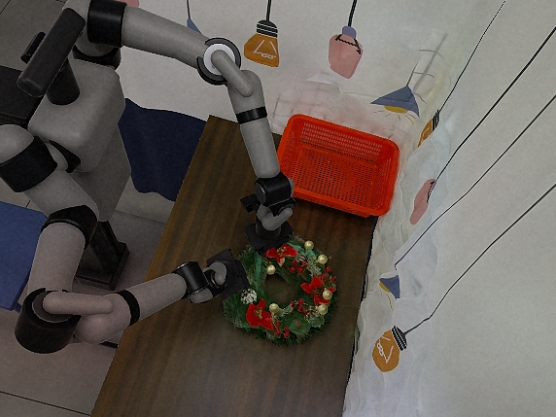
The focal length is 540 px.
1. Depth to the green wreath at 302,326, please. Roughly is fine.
1.3 m
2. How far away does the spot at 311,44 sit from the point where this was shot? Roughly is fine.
1.3 m
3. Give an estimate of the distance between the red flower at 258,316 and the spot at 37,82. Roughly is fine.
0.7 m
